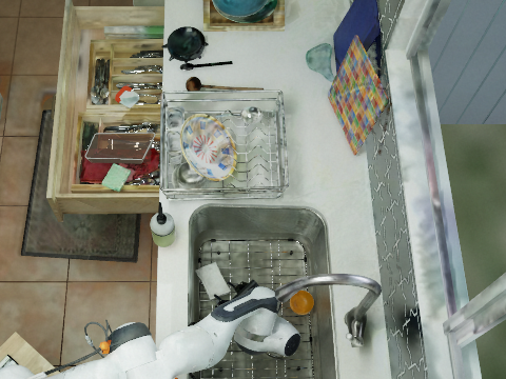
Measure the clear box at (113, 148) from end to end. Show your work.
Actual size ≈ 19.9 cm
Endpoints: (88, 148), (149, 148)
Size in pixels = 149 - 88 = 61 px
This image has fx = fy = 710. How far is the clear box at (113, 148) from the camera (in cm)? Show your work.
Distance from the camera = focal length × actual size / size in pixels = 710 × 19.9 / 61 = 231.6 cm
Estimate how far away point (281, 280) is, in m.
2.322
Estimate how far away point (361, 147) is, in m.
2.253
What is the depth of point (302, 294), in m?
2.263
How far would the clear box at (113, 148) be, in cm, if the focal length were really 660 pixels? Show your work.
Distance from the camera = focal length × actual size / size in pixels = 660 × 19.9 / 61 = 215.3 cm
